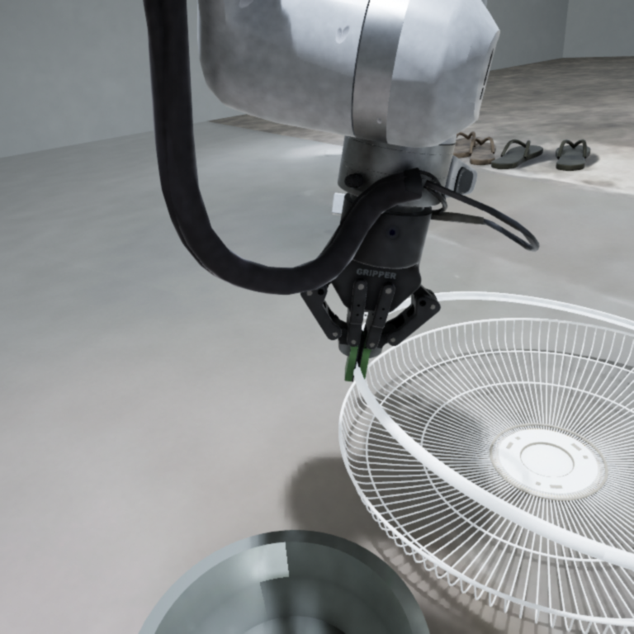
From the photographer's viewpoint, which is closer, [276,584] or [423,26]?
[423,26]

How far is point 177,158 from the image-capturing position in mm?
325

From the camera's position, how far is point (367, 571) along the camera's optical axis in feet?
1.481

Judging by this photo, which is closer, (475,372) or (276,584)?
(276,584)

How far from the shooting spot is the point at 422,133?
0.324 metres

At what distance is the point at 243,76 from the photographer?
32.4cm

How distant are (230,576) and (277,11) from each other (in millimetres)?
431

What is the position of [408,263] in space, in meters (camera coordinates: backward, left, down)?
(-0.455, -0.076, -0.044)

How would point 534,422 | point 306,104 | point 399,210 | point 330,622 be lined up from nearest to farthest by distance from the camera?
point 306,104
point 399,210
point 330,622
point 534,422

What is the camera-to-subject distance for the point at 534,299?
758mm

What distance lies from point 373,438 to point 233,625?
25.7cm

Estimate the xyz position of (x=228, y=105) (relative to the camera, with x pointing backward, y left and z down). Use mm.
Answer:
(-358, 58, -138)

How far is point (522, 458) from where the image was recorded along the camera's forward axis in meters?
0.624

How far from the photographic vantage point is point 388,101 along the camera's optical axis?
1.017ft

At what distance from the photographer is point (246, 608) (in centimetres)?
47.7

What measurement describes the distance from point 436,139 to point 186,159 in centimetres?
15.1

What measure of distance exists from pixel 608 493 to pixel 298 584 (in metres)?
0.332

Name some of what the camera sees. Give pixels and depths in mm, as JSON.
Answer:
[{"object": "white clamp ring", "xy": [572, 542], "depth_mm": 353}, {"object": "slipper", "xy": [518, 153], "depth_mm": 1877}]
